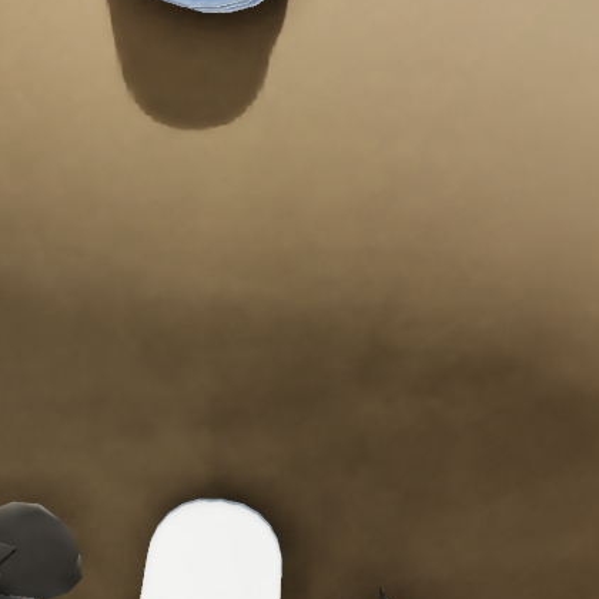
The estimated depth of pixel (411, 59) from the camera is 13 cm.
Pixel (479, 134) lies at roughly 13 cm from the camera.
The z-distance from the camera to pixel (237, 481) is 14 cm.
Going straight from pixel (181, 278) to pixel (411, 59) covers 4 cm.
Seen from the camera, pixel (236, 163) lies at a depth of 13 cm.
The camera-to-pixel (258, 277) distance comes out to 14 cm.
